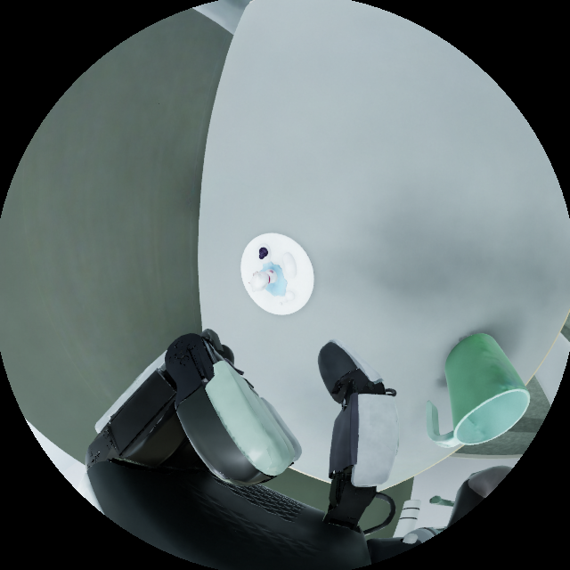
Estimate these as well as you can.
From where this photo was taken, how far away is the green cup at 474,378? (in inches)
roughly 4.4in
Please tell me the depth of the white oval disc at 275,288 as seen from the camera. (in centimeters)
roughly 25.7cm
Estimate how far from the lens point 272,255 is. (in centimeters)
roughly 24.6cm
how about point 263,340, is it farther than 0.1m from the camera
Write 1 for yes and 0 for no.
1
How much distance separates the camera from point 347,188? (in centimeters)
roughly 18.5cm
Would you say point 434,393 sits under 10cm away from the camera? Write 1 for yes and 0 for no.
0
